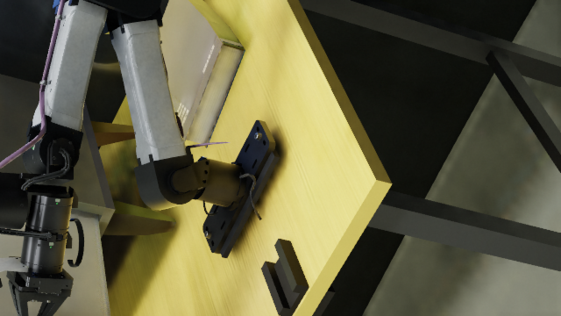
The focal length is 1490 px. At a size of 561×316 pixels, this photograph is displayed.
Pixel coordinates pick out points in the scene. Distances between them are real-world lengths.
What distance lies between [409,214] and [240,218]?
0.247 metres

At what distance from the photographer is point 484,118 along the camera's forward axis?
3.008 metres

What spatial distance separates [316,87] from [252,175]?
154 mm

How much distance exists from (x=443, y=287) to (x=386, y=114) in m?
0.368

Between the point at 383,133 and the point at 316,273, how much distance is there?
108.9 centimetres

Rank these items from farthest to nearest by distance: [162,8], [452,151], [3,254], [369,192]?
[452,151] → [162,8] → [3,254] → [369,192]

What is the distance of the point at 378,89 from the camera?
115.59 inches

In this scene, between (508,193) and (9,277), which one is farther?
(508,193)

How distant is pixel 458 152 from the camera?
3064 mm

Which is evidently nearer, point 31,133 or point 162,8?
point 31,133

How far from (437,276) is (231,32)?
3.002 ft

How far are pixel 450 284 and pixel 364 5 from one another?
0.688 meters

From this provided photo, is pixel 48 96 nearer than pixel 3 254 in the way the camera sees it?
Yes

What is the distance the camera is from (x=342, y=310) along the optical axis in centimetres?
321.6

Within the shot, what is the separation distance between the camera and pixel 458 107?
9.914 ft

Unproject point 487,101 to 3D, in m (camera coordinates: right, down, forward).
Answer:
(0.419, -0.114, 3.011)

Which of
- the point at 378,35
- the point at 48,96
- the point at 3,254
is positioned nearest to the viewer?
the point at 48,96

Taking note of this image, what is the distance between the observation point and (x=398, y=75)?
293.2 cm

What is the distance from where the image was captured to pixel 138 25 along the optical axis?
2063mm

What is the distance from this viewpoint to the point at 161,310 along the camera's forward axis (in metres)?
2.344

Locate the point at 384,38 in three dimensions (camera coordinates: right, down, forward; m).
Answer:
(0.200, -0.230, 2.870)

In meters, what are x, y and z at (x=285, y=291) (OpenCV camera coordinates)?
(0.006, 0.178, 1.988)

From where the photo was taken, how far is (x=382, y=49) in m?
2.884
